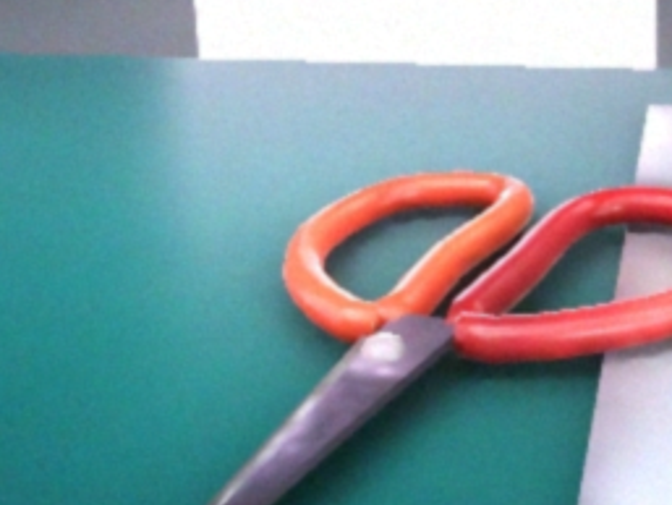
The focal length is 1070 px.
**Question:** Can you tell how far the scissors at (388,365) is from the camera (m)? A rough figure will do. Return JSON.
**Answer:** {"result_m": 0.17}

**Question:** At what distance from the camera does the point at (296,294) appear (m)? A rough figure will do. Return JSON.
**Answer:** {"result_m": 0.21}

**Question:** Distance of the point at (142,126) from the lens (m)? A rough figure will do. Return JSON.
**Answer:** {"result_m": 0.35}

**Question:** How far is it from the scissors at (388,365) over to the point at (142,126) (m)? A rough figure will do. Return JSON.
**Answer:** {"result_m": 0.20}

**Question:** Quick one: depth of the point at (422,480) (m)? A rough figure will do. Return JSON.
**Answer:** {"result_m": 0.16}

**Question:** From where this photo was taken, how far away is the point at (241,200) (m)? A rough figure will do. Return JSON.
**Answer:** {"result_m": 0.28}

